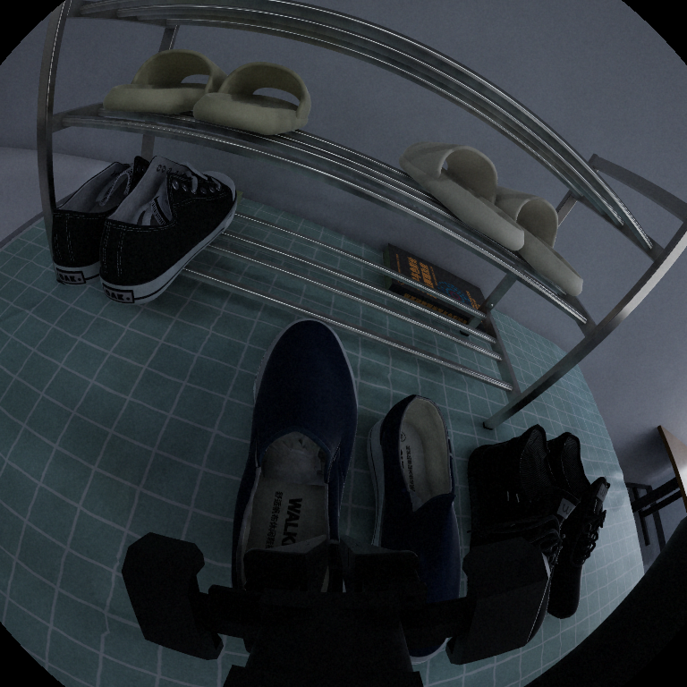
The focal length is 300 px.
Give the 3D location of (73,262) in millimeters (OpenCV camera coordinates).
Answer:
(-240, -72, 189)

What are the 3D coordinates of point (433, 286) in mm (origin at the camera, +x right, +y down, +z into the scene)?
(177, -112, 576)

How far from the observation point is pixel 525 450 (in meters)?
0.32

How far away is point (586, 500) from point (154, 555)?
1.400ft

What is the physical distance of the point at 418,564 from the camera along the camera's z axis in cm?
10.8

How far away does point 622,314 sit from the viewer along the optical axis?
9.22 inches

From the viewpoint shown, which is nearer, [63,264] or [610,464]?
[63,264]

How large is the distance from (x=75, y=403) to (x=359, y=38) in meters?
0.42

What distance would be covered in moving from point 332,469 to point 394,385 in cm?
22.0

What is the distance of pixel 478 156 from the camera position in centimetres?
28.7

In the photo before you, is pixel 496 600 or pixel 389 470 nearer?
pixel 496 600

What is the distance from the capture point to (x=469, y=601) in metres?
0.08

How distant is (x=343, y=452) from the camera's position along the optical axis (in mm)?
207

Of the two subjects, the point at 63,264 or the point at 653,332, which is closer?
the point at 63,264

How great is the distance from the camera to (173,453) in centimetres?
23.1

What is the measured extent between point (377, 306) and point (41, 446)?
1.317 ft

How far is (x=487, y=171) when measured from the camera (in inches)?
12.30
